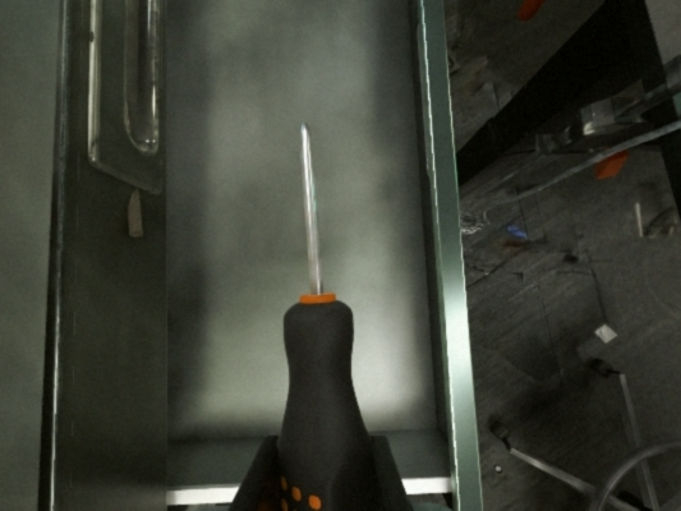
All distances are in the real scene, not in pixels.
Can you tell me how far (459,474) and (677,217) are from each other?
4.527 feet

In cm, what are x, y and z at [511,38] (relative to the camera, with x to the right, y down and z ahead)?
(63.1, -80.1, 100.5)

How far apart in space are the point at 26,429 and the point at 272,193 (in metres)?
0.214

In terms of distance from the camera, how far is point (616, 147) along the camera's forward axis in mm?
217

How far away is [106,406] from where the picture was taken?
13.3 cm

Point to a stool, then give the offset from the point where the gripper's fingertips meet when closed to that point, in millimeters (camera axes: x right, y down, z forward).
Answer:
(650, 498), offset (822, 570, 626)

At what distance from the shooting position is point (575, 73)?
1.075ft

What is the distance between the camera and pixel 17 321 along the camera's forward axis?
0.321ft

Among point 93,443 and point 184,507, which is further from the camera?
point 184,507

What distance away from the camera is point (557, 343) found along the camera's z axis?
0.919 m

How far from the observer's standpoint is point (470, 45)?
1.002m

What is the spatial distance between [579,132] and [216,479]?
394 millimetres

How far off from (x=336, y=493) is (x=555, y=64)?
19.77 inches

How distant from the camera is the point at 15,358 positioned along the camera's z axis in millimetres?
97

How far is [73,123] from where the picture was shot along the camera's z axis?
122 millimetres

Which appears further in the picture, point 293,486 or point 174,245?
point 174,245

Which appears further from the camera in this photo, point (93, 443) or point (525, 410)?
point (525, 410)

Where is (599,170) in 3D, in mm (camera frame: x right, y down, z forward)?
(307, -101, 323)
